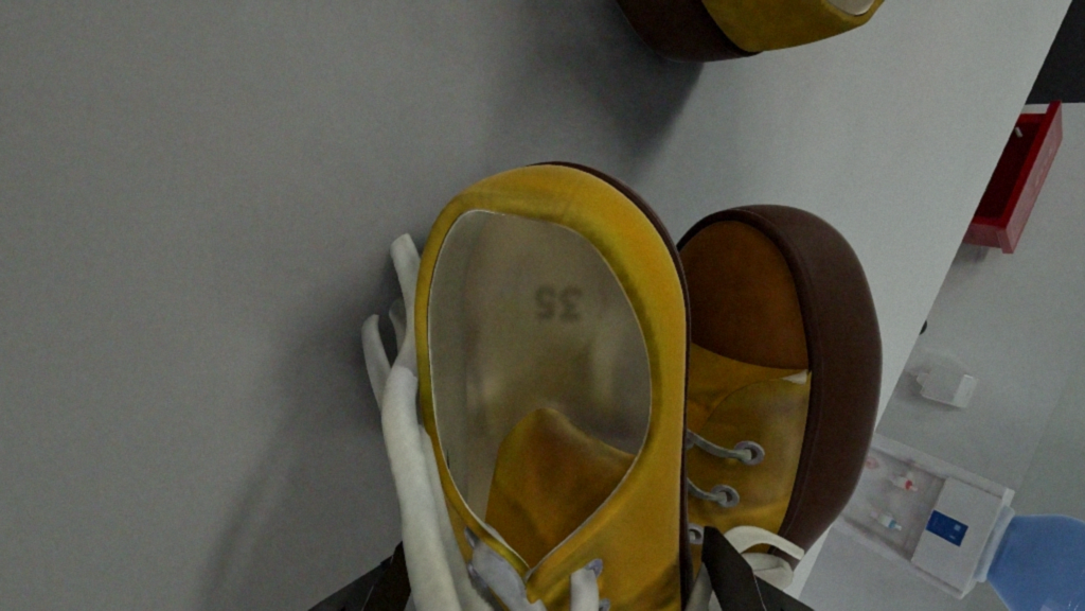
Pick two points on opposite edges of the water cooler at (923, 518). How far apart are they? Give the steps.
True size ~ 27.8 cm
Opposite edges: (902, 566), (949, 463)
Size in pixels = sqrt((949 - 902)**2 + (566 - 463)**2) = 113 px
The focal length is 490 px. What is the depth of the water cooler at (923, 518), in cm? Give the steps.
Distance from the camera = focal length * true size / size in pixels = 490 * 27.8 / 113 = 120.5 cm
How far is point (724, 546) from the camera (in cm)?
12.3
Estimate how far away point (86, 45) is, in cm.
9.2
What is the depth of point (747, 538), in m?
0.14
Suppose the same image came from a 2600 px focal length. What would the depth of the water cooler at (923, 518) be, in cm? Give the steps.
Distance from the camera = focal length * true size / size in pixels = 2600 * 27.8 / 113 = 639.6 cm
